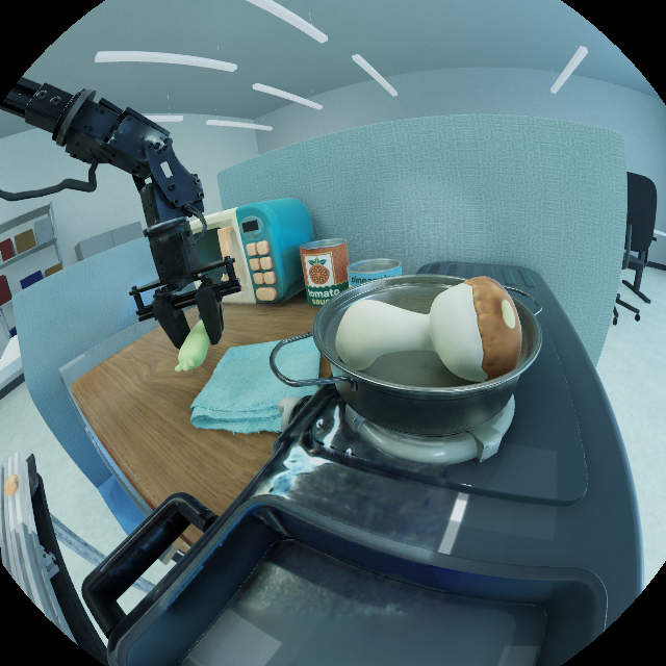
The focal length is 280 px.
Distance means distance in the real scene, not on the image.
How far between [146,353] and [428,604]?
1.337 ft

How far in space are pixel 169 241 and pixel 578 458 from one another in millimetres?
278

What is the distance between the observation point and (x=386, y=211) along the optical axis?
374 mm

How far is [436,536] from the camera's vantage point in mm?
68

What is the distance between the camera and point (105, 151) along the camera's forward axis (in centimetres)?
12.1

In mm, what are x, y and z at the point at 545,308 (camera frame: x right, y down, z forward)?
(184, -21, 191)

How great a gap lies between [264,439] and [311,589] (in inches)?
4.38

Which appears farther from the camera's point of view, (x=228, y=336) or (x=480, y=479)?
(x=228, y=336)

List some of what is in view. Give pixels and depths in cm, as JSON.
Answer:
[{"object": "mushroom toy", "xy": [469, 319], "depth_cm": 8.2}]

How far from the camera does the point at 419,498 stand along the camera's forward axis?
83 mm

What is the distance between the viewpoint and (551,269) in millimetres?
293

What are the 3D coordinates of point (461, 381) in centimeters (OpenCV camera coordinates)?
(5.8, 2.2, 11.6)

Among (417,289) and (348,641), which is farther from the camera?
(417,289)

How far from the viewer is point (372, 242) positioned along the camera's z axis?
1.342 ft

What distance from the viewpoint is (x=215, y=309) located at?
21.3 centimetres

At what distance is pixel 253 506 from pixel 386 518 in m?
0.05

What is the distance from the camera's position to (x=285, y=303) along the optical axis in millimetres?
416
